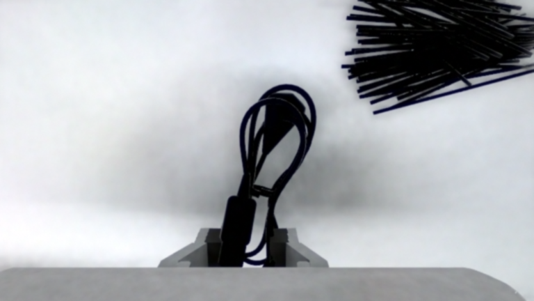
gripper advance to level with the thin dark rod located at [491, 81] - 25mm
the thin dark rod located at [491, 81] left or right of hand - right
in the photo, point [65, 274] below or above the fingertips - below
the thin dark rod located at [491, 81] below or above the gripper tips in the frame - above
